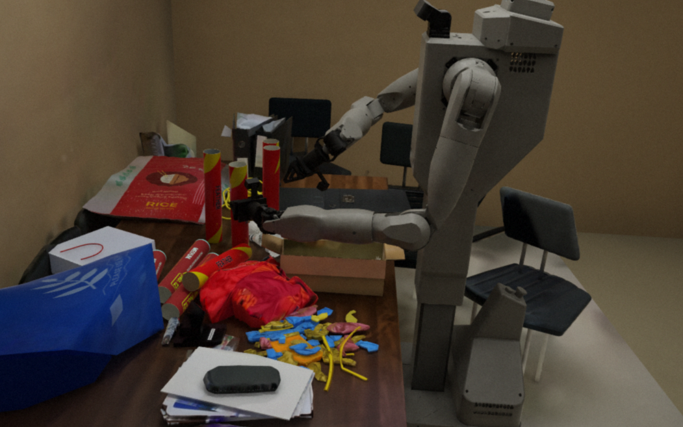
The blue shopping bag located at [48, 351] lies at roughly 1.5 m from the camera.
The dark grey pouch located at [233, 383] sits 1.5 m from the camera.
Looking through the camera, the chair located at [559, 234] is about 2.7 m away.
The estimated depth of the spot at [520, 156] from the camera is 2.1 m.
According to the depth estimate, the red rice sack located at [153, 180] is 2.8 m from the camera.
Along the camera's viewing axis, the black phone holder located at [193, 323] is 1.8 m out.
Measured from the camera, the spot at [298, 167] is 2.2 m away.
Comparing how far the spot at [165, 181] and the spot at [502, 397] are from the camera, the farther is the spot at [165, 181].
